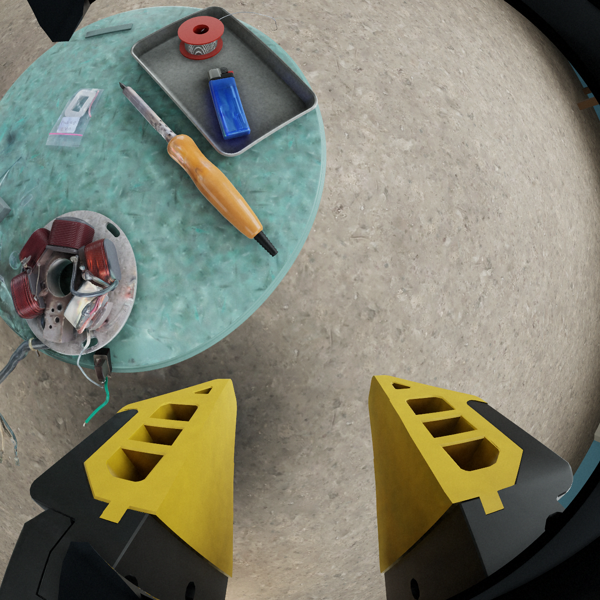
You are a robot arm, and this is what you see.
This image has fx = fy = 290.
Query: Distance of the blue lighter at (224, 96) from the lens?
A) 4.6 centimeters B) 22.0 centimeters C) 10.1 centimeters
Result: B
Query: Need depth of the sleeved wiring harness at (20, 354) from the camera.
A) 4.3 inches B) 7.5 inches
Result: B
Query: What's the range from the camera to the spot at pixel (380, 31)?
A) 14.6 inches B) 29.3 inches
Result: B
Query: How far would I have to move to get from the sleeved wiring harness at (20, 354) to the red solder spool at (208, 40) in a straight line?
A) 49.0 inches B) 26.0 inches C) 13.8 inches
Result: C
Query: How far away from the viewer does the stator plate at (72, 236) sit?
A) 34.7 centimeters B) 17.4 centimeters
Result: B
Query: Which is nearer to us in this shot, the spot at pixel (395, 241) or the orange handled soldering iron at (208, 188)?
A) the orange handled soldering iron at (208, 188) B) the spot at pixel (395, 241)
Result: A
